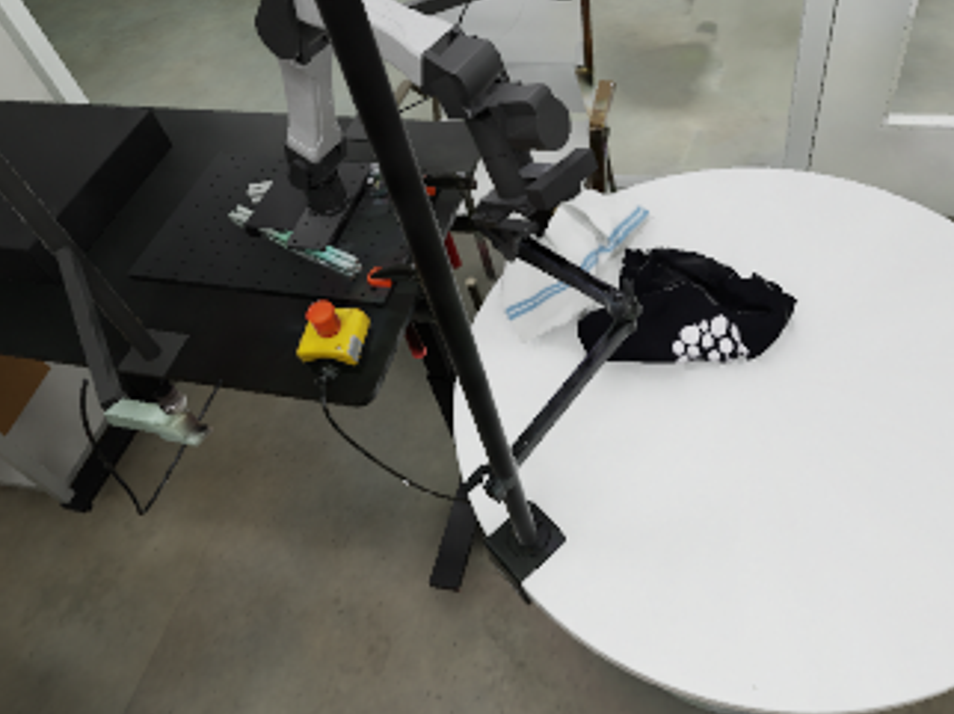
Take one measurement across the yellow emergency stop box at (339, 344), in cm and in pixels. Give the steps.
Real span ≈ 10.6 cm
Opposite edges: (305, 364), (373, 326)
Apparent span = √((373 − 305)² + (364 − 326)²) = 78 px
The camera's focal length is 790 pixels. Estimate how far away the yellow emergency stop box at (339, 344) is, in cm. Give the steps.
Depth = focal length × real span ÷ apparent span = 790 × 10.6 ÷ 78 = 107.4 cm
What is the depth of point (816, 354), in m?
1.158
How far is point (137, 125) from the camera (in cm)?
142.2
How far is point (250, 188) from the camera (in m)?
1.342
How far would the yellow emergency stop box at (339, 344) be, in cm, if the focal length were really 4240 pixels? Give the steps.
Depth = focal length × real span ÷ apparent span = 4240 × 10.6 ÷ 78 = 576.2 cm
